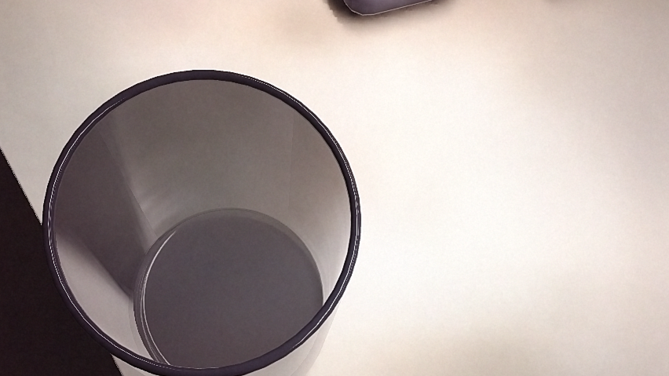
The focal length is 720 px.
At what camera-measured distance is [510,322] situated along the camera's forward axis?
0.266 meters

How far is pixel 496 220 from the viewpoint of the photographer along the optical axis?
0.280 meters

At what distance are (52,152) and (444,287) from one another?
158 mm

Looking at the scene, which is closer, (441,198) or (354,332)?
(354,332)

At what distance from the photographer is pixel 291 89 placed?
0.968 ft

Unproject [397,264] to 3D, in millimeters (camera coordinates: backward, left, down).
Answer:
(-271, -24, 29)

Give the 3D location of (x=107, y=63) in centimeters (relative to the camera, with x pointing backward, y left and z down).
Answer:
(-29.4, 9.2, -5.0)

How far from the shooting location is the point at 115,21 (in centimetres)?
30.1

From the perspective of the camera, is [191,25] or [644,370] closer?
[644,370]

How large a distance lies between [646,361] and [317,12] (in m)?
0.190

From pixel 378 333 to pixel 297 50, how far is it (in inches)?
4.78

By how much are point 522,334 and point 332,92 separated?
120mm

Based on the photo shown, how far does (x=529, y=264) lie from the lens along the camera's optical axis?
274 millimetres

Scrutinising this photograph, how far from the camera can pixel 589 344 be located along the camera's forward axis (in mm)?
264

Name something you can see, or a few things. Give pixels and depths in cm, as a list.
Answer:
- grey tumbler [242, 187]: 24.3 cm

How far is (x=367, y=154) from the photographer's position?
0.287m

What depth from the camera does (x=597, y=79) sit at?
12.08 inches

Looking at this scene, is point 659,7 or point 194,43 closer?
point 194,43
